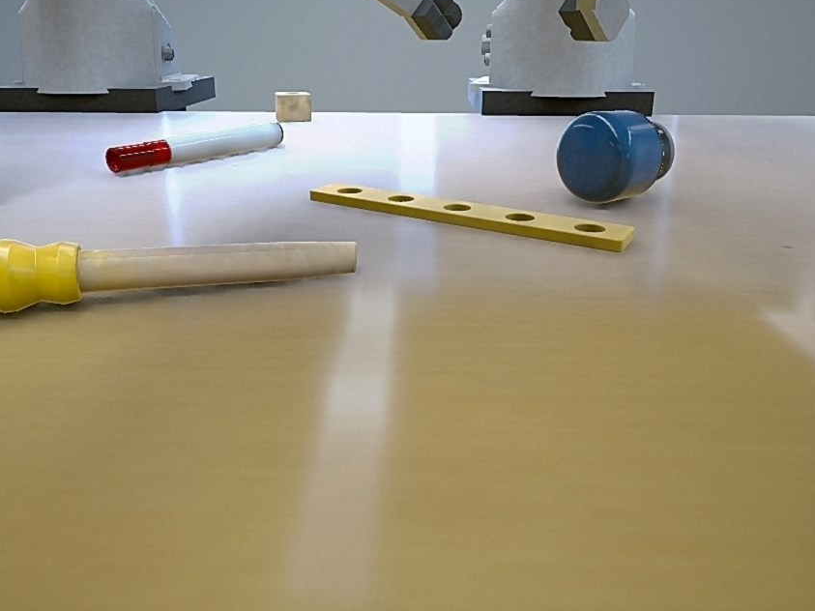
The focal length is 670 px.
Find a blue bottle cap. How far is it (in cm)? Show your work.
Position in the image: (608, 161)
Opposite edges: (555, 157), (673, 157)
Size in the image = 673 - 555 = 118 px
Actual size ≈ 5.9 cm
Distance from the camera = focal length × actual size / size in the image = 670 × 5.9 / 118 = 33.5 cm
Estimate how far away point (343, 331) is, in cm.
18.6
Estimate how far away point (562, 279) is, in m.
0.225
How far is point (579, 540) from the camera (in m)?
0.109
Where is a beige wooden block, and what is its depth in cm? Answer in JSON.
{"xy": [296, 110], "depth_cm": 61.8}
